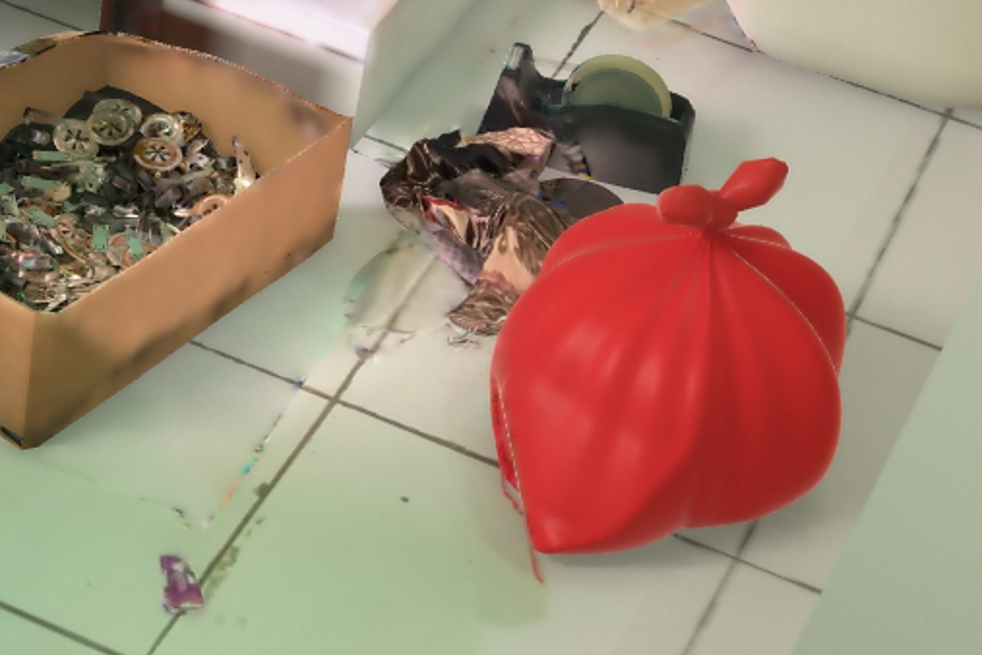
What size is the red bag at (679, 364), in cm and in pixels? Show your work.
Real span ≈ 26.2 cm
Edge pixels: (492, 430), (844, 307)
Apparent span = √((844 − 492)² + (430 − 307)²) = 373 px
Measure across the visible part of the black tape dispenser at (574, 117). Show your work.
Real span ≈ 16.1 cm
Edge pixels: (494, 91), (689, 155)
Apparent span = √((689 − 494)² + (155 − 91)²) = 205 px
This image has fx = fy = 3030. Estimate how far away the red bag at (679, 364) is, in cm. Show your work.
Distance from the camera = focal length × real span ÷ apparent span = 3030 × 26.2 ÷ 373 = 212.8 cm
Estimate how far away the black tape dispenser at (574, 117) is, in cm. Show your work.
Distance from the camera = focal length × real span ÷ apparent span = 3030 × 16.1 ÷ 205 = 238.0 cm
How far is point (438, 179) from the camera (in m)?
2.36
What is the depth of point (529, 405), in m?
2.07
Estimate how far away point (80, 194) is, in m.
2.33
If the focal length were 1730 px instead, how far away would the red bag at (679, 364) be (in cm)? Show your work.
Distance from the camera = focal length × real span ÷ apparent span = 1730 × 26.2 ÷ 373 = 121.5 cm
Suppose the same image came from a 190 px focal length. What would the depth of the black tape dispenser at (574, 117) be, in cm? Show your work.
Distance from the camera = focal length × real span ÷ apparent span = 190 × 16.1 ÷ 205 = 14.9 cm
